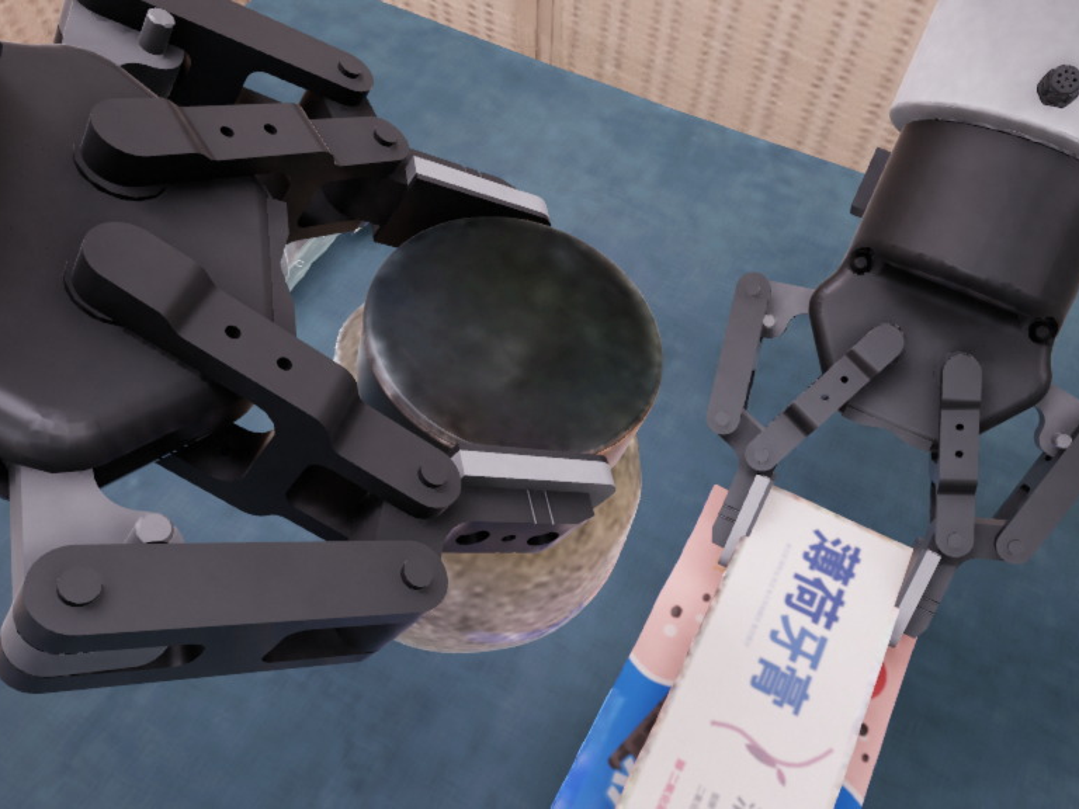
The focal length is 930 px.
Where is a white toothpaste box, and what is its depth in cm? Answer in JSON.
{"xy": [762, 666], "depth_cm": 31.0}
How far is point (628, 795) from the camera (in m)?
0.28
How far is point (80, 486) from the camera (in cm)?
13.1
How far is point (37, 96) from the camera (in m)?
0.15
